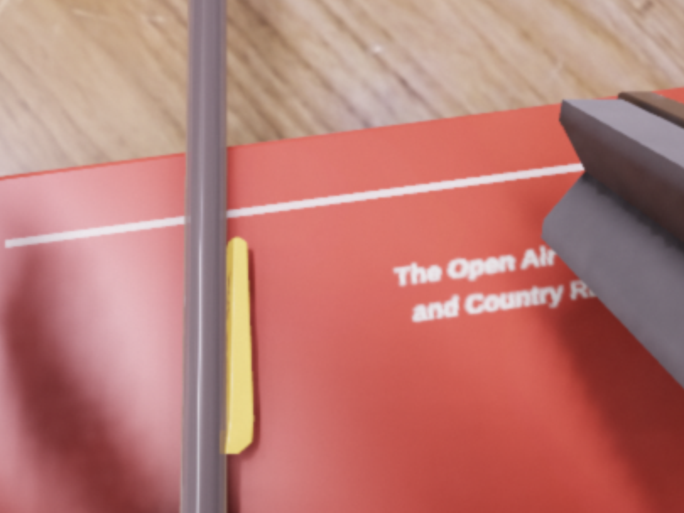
Query: Please estimate how far the spot at (44, 262) lies from the mechanical pencil at pixel (222, 361).
(a) 0.4 cm (b) 3.7 cm (c) 0.9 cm (d) 1.8 cm
Result: (b)
Query: Give the depth of the mechanical pencil at pixel (222, 361) relative to the camera.
(a) 21.1 cm (b) 12.8 cm (c) 4.7 cm (d) 7.7 cm
Result: (b)
Query: For this image, determine the depth of the spot at (301, 191).
(a) 9.9 cm (b) 14.2 cm (c) 20.5 cm
Result: (b)
